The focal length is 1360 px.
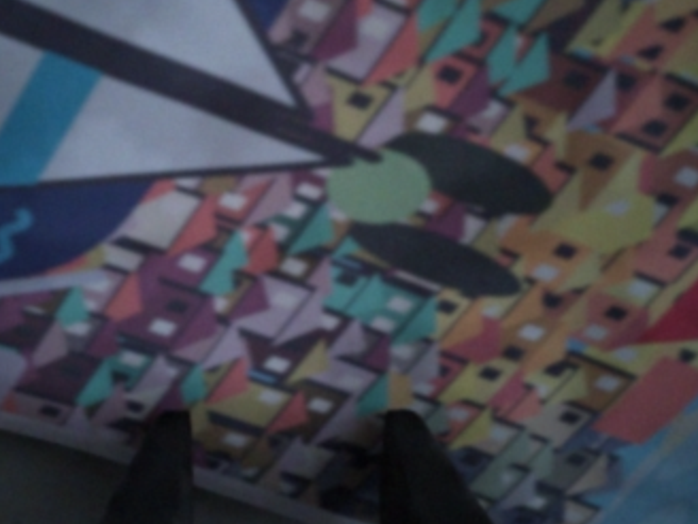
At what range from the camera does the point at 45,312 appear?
0.13m

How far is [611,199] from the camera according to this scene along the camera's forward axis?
0.417 feet

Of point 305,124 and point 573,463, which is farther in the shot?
point 573,463

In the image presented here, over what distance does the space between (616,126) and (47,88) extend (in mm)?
50

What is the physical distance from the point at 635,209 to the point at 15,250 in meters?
0.06

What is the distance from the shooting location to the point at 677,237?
130mm

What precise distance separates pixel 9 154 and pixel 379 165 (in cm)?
3.3

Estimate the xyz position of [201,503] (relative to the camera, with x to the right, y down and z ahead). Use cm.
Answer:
(-1.7, 2.8, 15.9)

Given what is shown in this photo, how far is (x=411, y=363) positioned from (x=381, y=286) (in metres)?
0.01

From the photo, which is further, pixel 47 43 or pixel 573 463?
pixel 573 463

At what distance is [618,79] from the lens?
0.12m

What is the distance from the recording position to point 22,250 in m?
0.12

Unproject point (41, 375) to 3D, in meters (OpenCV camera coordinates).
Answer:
(-0.031, 0.011, 0.136)

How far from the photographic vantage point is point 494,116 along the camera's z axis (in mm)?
120

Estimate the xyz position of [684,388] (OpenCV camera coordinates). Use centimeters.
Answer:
(3.4, 1.3, 14.3)

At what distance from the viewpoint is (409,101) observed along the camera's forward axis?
11.9 cm

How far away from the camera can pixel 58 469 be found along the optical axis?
15.4 centimetres

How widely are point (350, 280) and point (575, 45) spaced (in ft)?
0.10

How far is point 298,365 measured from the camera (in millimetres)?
138
